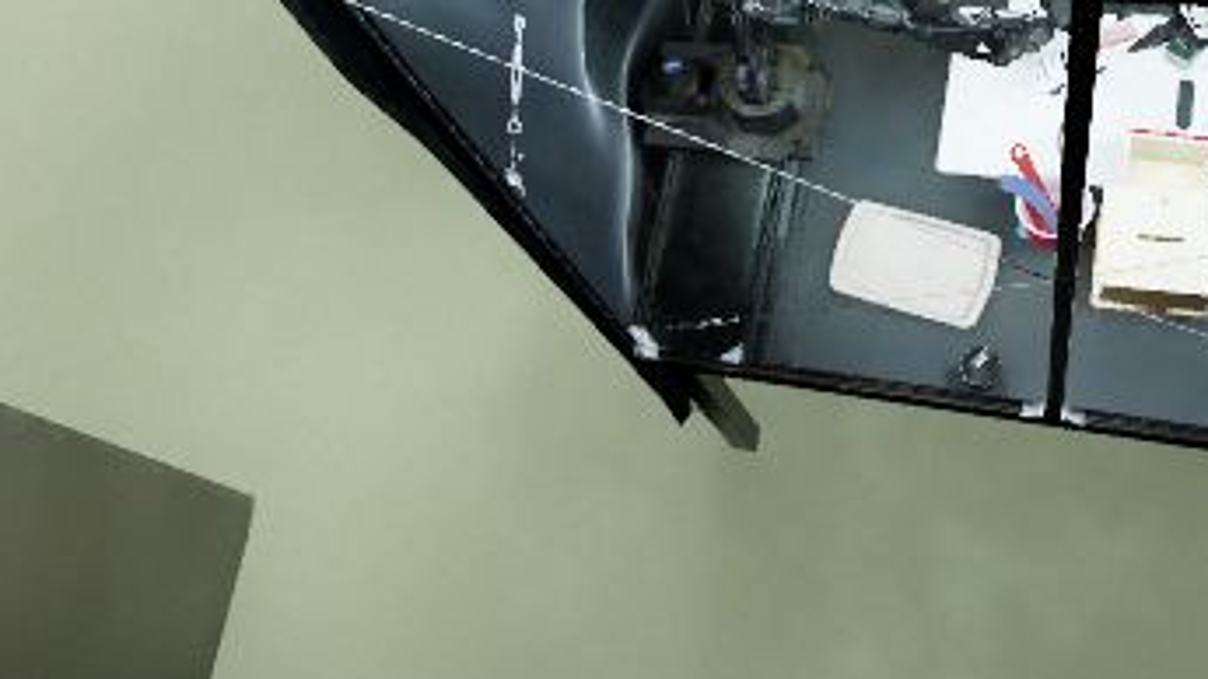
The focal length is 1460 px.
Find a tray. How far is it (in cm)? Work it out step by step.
Pixel: (919, 260)
Endpoints: (901, 311), (928, 217)
Size in pixels = sqrt((928 - 901)^2 + (311 - 217)^2) = 98 px
True size ≈ 15.3 cm
Depth = focal length * true size / size in pixels = 1460 * 15.3 / 98 = 227.9 cm
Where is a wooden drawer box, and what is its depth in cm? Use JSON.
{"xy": [1143, 229], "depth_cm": 199.3}
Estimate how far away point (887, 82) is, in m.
2.312
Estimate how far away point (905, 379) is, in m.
2.136
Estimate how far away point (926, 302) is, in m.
2.162
